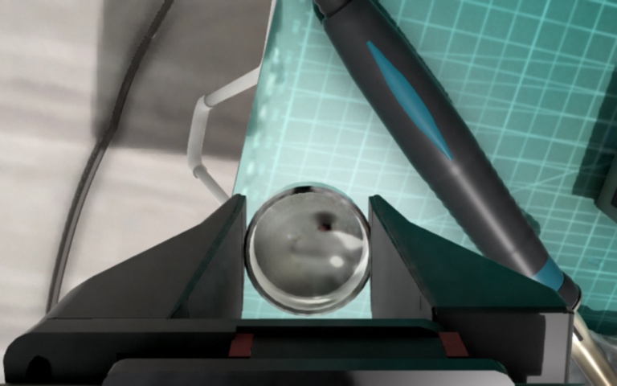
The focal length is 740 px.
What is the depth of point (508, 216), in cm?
24.4
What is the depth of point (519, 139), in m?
0.27
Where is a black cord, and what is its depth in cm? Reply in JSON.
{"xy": [67, 236], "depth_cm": 49.3}
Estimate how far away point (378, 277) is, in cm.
15.9
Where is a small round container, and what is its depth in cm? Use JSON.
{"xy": [311, 258], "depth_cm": 18.5}
